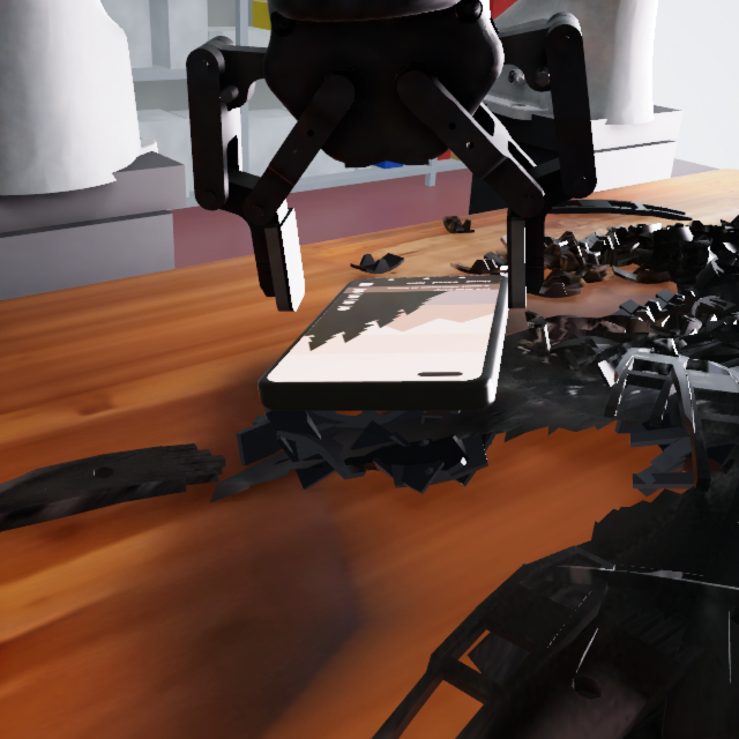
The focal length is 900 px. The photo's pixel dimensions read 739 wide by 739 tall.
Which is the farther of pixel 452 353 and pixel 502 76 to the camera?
pixel 502 76

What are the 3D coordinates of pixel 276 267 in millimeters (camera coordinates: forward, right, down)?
(353, -36, -40)

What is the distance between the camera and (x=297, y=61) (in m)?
0.311

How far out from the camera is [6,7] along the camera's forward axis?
48.5 cm

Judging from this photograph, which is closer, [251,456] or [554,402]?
[251,456]

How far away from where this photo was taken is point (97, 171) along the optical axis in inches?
21.26

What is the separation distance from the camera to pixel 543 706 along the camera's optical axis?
0.623 feet

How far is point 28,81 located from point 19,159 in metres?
0.044

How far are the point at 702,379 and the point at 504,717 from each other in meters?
0.150

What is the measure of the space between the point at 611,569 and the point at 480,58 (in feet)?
0.569

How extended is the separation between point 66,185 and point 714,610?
44.0 cm

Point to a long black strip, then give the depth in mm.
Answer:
(669,214), 614 mm

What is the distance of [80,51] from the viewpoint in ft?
1.708

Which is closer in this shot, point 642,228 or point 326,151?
point 326,151

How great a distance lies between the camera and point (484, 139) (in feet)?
1.012

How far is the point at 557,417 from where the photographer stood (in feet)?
1.071

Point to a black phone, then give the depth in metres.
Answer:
(375, 363), 0.313 metres

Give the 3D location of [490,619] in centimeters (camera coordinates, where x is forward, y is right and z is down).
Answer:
(21.3, 2.9, 5.9)

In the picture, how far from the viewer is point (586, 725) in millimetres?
184
